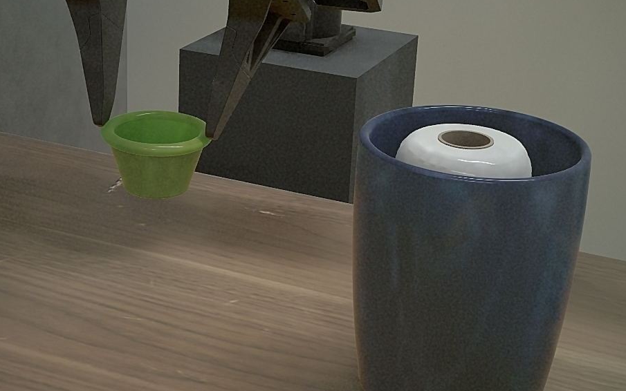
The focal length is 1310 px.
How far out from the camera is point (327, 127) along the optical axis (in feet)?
3.08

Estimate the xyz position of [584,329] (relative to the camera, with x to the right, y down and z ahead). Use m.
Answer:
(0.118, 0.058, 0.568)

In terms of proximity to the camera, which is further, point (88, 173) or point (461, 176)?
point (88, 173)

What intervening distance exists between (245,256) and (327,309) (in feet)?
0.21

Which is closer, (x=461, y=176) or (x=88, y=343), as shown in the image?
(x=461, y=176)

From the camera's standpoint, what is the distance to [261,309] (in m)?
0.57

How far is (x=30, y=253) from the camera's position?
0.61m

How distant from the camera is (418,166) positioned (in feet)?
1.49

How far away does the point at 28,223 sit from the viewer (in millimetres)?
643

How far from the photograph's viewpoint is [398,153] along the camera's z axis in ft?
1.54

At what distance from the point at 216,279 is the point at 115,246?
5.9cm

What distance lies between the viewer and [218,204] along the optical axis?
680 millimetres

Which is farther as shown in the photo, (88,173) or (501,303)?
(88,173)

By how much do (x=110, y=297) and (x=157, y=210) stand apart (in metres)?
0.10

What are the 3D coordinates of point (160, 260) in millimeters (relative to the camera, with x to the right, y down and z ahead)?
(-71, 31, 611)

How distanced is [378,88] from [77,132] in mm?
802

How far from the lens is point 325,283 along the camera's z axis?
597 mm
